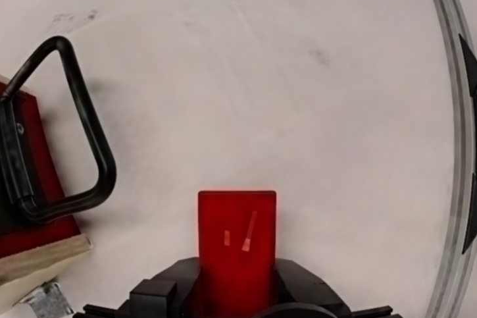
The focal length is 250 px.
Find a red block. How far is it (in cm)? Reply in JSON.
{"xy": [239, 224], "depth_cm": 9.2}
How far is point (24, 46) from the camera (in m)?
0.135
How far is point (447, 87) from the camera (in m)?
0.141
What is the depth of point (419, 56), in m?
0.140
